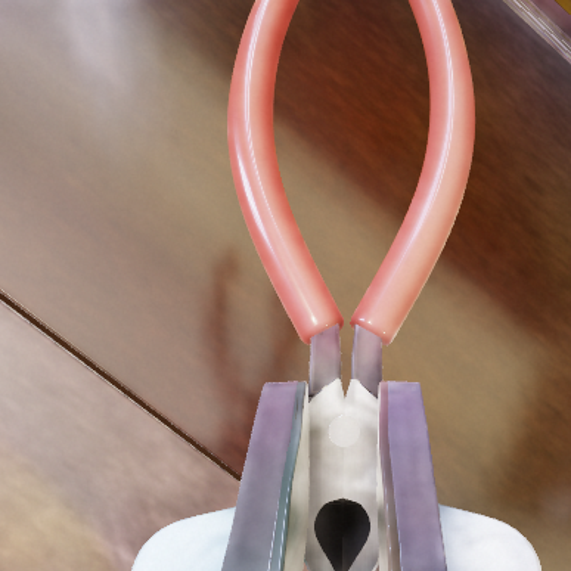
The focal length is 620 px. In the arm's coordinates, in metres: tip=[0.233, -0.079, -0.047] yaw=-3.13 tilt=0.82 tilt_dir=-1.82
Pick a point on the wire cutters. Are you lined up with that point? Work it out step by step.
Wire cutters: pixel (406, 267)
Going straight down, the gripper lands at: (335, 426)
Gap right in the image ~ 0.010 m
Gap up in the image ~ 0.028 m
Image right, in the arm's axes = (cos(yaw), sin(yaw)) = (cos(-3.13), sin(-3.13)) = (-1.000, -0.012)
Image up, in the arm's axes = (-sin(yaw), cos(yaw)) = (0.012, -1.000)
Move = gap right * image right + gap up * image up = 0.010 * (-1.000, -0.012) + 0.028 * (0.012, -1.000) = (-0.010, -0.028) m
Goal = tip + move = (0.233, -0.079) + (-0.010, -0.028) = (0.223, -0.107) m
Length of the move = sqrt((-0.010)**2 + (-0.028)**2) = 0.030 m
Lined up (within 0.02 m)? 0.030 >= 0.02, so no
